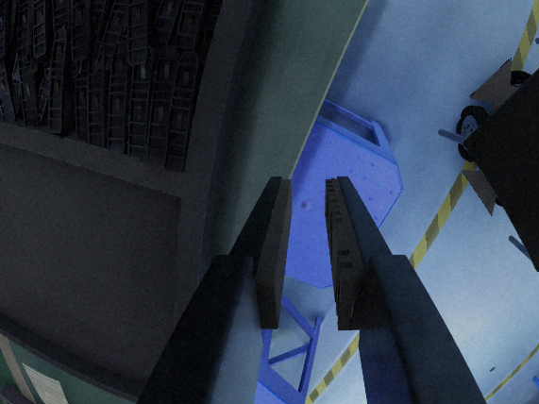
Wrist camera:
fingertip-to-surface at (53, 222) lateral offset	Left by 19.1cm
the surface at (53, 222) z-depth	18.0cm
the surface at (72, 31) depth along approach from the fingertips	4.6cm
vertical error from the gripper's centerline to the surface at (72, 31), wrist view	Up by 8.0cm
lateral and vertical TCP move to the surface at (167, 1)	Left by 7.1cm / up by 8.6cm
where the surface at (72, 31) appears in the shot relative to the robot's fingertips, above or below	Above
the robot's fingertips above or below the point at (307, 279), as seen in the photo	Above
